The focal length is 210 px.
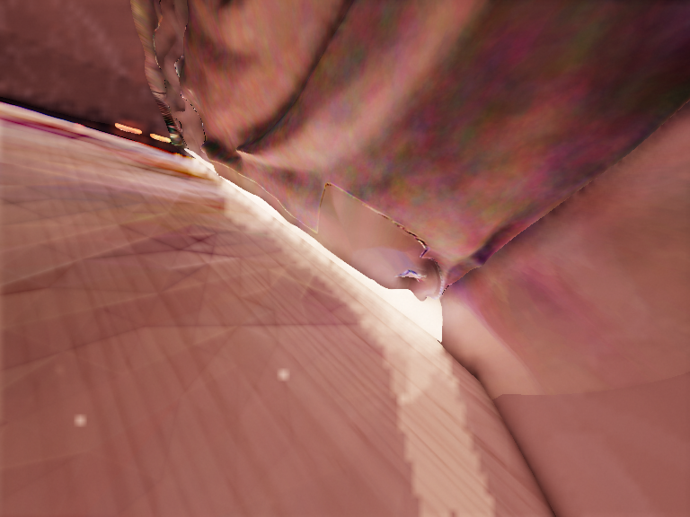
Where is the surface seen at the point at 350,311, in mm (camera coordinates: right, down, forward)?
(5, 44, 175)

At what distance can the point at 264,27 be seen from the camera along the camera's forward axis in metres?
0.17

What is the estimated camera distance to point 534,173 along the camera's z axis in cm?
9.7

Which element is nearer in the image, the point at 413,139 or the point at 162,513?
the point at 162,513

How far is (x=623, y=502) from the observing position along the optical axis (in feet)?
0.28

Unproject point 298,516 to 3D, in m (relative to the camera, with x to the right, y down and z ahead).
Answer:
(-0.016, 0.088, 0.071)

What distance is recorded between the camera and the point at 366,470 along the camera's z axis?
8.8 cm

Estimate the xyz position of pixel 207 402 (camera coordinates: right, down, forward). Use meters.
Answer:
(-0.058, 0.061, 0.088)

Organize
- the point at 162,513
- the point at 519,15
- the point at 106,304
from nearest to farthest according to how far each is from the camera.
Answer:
the point at 162,513 → the point at 519,15 → the point at 106,304

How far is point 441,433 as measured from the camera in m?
0.11

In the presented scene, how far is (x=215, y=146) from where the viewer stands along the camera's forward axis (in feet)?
1.13

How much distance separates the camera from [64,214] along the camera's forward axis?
14.8 centimetres

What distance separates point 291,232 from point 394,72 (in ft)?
0.62

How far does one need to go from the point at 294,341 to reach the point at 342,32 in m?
0.20

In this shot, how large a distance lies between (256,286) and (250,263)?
0.103ft

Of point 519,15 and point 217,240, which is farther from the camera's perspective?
point 217,240

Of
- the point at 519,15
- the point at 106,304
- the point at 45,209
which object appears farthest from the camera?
the point at 45,209

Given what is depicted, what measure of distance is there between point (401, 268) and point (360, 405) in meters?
0.11

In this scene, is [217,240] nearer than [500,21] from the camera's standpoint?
No

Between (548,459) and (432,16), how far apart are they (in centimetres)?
23.2

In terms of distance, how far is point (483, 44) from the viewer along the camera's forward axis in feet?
0.32

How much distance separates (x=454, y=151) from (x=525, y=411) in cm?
16.2

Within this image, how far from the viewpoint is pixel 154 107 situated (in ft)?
1.27
